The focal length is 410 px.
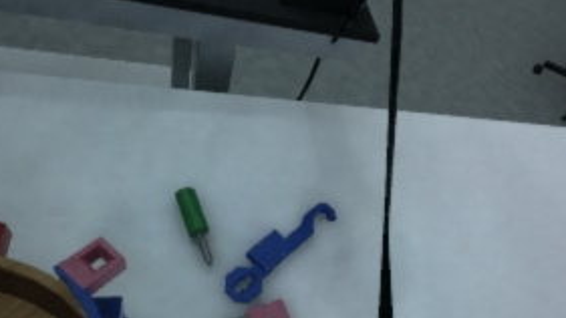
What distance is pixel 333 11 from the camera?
0.466m

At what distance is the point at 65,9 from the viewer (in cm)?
42.3

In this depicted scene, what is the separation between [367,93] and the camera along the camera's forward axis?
1.754m

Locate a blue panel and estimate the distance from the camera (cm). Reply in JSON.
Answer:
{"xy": [73, 268], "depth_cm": 20.8}

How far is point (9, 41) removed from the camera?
1.444m

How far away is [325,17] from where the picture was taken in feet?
1.519

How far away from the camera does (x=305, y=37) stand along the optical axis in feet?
1.562

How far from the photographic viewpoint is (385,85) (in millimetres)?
1822

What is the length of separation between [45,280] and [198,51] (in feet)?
0.968

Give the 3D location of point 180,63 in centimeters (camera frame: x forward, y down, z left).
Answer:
(102.0, -21.1, 22.1)

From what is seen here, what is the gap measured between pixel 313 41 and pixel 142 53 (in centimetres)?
120.8

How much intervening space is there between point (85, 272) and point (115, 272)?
14mm

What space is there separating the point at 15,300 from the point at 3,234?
4.1cm

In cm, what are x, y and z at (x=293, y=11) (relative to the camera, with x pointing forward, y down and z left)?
(45.3, -15.1, -1.6)

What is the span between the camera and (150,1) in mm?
412
